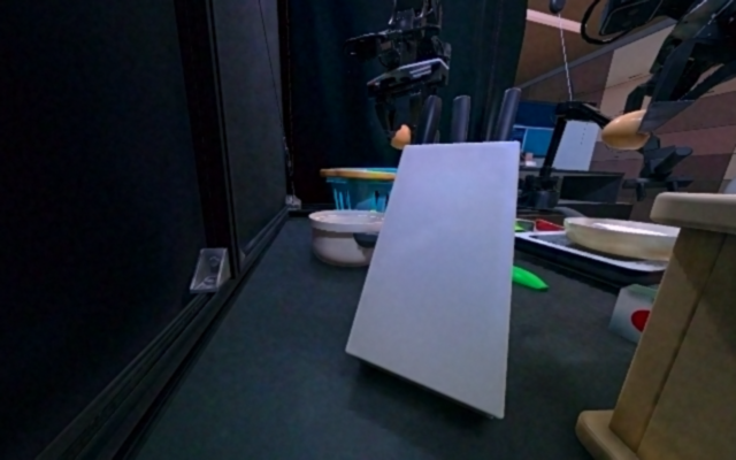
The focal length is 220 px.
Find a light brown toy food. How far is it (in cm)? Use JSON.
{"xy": [626, 128], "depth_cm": 25.0}
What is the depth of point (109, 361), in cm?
11.0
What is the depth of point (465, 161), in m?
0.132
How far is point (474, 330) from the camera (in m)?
0.100
